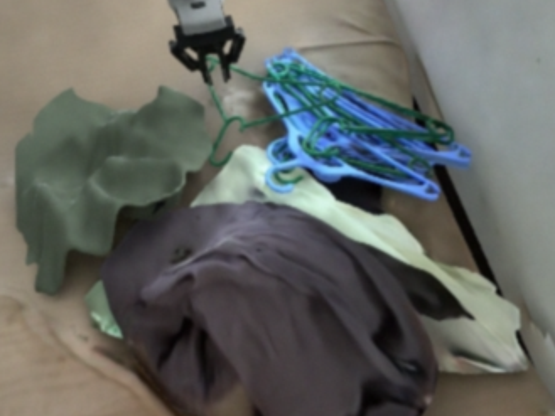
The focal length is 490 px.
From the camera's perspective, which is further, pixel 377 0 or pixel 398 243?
pixel 377 0

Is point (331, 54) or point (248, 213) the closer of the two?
point (248, 213)

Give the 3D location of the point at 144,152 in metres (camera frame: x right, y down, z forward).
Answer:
(-0.230, -0.097, 0.914)

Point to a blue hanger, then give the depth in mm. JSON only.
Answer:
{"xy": [415, 191], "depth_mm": 787}

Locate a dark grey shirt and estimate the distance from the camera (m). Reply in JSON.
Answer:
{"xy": [238, 295], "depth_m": 0.660}

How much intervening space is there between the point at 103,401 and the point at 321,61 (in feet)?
2.507

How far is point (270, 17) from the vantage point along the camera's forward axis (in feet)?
3.765

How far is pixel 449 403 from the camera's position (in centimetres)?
65.0

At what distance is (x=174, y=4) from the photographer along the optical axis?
76.8 centimetres

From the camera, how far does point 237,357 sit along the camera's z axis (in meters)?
0.639

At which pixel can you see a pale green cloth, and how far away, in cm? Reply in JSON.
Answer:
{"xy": [96, 304], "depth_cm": 79.7}

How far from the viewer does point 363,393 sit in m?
0.598

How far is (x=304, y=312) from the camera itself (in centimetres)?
63.8

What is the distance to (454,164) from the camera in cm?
85.2

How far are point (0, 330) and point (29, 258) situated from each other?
125 millimetres

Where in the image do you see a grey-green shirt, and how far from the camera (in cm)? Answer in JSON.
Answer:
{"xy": [98, 162], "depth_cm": 96.3}

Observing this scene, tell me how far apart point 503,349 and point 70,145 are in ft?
2.759

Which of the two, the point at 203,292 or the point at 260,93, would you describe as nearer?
the point at 203,292

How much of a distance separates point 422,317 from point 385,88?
518 mm

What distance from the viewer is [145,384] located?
2.361ft

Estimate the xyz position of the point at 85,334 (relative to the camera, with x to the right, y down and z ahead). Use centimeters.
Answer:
(-28.9, 19.6, 78.3)
